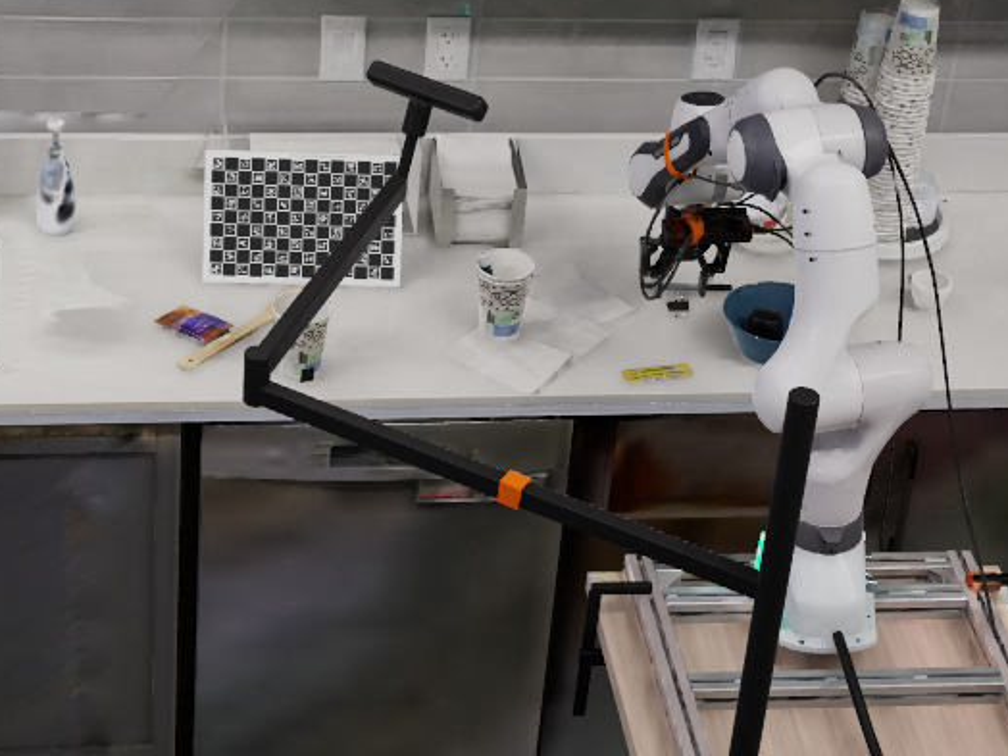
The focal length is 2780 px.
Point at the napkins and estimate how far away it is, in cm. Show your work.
Position in the image: (460, 158)
Opposite edges: (442, 165), (517, 165)
Size in pixels = 517 - 442 = 75 px
Real size ≈ 12.2 cm
Depth = focal length * real size / size in pixels = 2780 * 12.2 / 75 = 452.2 cm
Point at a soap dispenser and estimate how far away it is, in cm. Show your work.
Position in the image: (62, 204)
Opposite edges: (56, 119), (56, 236)
Size in pixels = 236 - 119 = 117 px
Real size ≈ 19.3 cm
Depth = focal length * real size / size in pixels = 2780 * 19.3 / 117 = 458.6 cm
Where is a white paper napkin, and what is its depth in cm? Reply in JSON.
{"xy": [478, 352], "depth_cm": 420.6}
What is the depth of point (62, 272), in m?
4.303
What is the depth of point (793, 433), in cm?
291.1
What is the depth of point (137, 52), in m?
4.394
